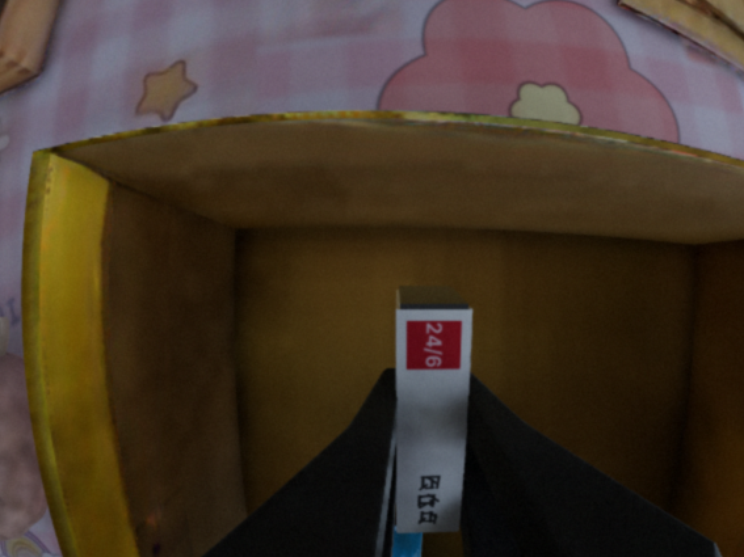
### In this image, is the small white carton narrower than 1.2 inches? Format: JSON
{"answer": true}

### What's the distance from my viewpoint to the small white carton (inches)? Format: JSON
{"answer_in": 3.3}

